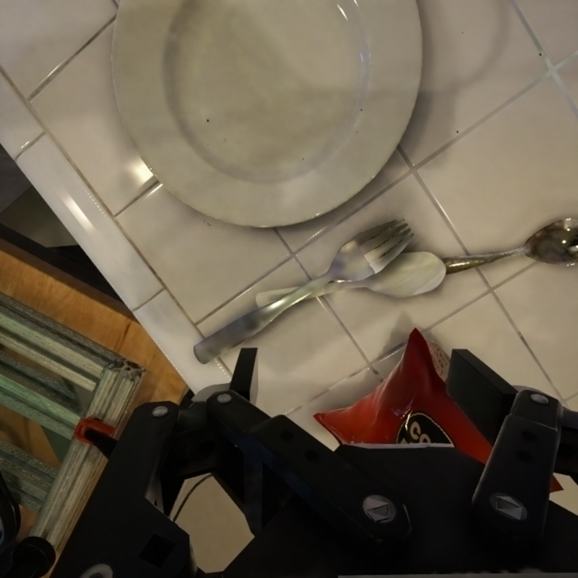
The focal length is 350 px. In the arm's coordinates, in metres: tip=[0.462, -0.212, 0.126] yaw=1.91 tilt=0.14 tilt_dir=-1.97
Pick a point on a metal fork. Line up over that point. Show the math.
Metal fork: pixel (346, 264)
Spot straight below the gripper: (337, 300)
Gap right in the picture ~ 0.007 m
Gap up in the picture ~ 0.031 m
Picture right, in the arm's axes = (cos(yaw), sin(yaw)) = (cos(1.91), sin(1.91)) = (-0.333, 0.943)
Picture up, in the arm's axes = (-sin(yaw), cos(yaw)) = (-0.943, -0.333)
Move = gap right * picture right + gap up * picture up = 0.007 * (-0.333, 0.943) + 0.031 * (-0.943, -0.333) = (-0.032, -0.004) m
Target = tip + move = (0.462, -0.212) + (-0.032, -0.004) = (0.430, -0.216) m
Length of the move = sqrt((-0.032)**2 + (-0.004)**2) = 0.032 m
Already lined up (within 0.02 m)? 0.032 >= 0.02, so no
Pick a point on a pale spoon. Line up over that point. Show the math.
Pale spoon: pixel (398, 277)
Spot straight below the gripper: (337, 300)
Gap right in the picture ~ 0.047 m
Gap up in the picture ~ 0.022 m
Picture right, in the arm's axes = (cos(yaw), sin(yaw)) = (cos(1.91), sin(1.91)) = (-0.333, 0.943)
Picture up, in the arm's axes = (-sin(yaw), cos(yaw)) = (-0.943, -0.333)
Move = gap right * picture right + gap up * picture up = 0.047 * (-0.333, 0.943) + 0.022 * (-0.943, -0.333) = (-0.036, 0.037) m
Target = tip + move = (0.462, -0.212) + (-0.036, 0.037) = (0.426, -0.175) m
Length of the move = sqrt((-0.036)**2 + 0.037**2) = 0.052 m
Already lined up (within 0.02 m)? 0.052 >= 0.02, so no
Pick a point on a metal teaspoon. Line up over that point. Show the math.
Metal teaspoon: pixel (561, 239)
Spot straight below the gripper: (337, 300)
Gap right in the picture ~ 0.163 m
Gap up in the picture ~ 0.052 m
Picture right, in the arm's axes = (cos(yaw), sin(yaw)) = (cos(1.91), sin(1.91)) = (-0.333, 0.943)
Picture up, in the arm's axes = (-sin(yaw), cos(yaw)) = (-0.943, -0.333)
Move = gap right * picture right + gap up * picture up = 0.163 * (-0.333, 0.943) + 0.052 * (-0.943, -0.333) = (-0.103, 0.136) m
Target = tip + move = (0.462, -0.212) + (-0.103, 0.136) = (0.359, -0.076) m
Length of the move = sqrt((-0.103)**2 + 0.136**2) = 0.171 m
Already lined up (within 0.02 m)? 0.171 >= 0.02, so no
